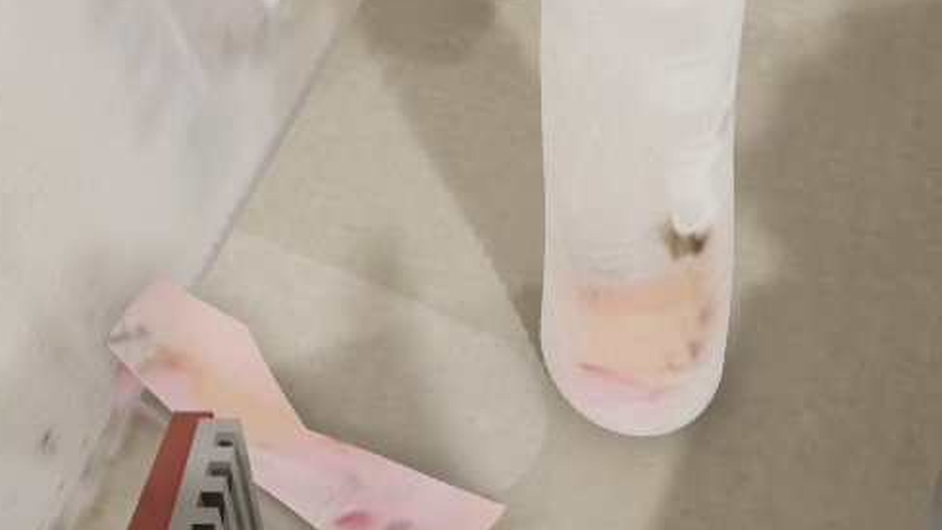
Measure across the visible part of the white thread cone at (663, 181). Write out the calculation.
Real size ≈ 4.3 cm
Edge pixels: (545, 180), (733, 183)
Apparent size = √((733 − 545)² + (183 − 180)²) = 188 px
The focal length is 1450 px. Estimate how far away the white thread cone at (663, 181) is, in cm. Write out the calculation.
Distance from the camera = focal length × real size ÷ apparent size = 1450 × 4.3 ÷ 188 = 33.2 cm
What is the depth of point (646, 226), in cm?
32.0
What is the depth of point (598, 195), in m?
0.316
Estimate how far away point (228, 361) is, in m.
0.405
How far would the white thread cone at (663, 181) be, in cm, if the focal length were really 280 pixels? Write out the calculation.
Distance from the camera = focal length × real size ÷ apparent size = 280 × 4.3 ÷ 188 = 6.4 cm
